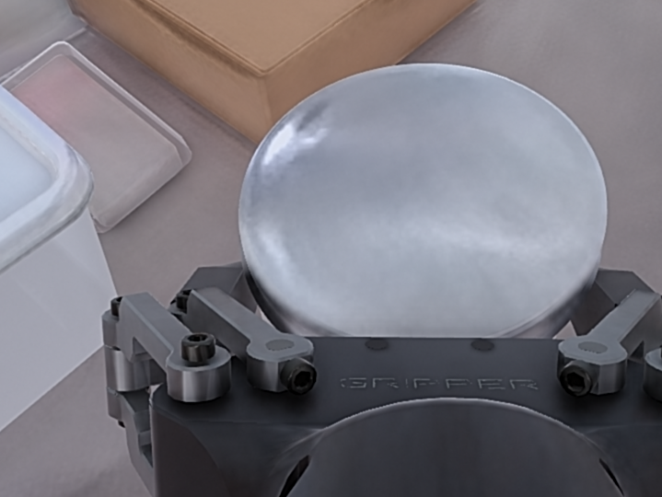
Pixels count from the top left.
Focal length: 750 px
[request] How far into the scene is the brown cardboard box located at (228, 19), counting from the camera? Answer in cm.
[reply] About 32.4 centimeters
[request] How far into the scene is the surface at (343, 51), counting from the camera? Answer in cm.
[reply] About 33.9 centimeters
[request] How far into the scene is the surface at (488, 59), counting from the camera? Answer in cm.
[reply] About 38.3 centimeters
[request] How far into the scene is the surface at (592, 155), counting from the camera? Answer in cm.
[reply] About 18.9 centimeters
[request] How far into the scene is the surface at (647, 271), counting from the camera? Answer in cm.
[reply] About 30.8 centimeters
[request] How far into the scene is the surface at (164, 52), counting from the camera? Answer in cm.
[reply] About 35.8 centimeters
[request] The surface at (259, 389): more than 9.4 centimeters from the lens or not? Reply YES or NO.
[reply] YES
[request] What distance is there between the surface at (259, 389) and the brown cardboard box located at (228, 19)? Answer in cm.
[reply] About 23.5 centimeters
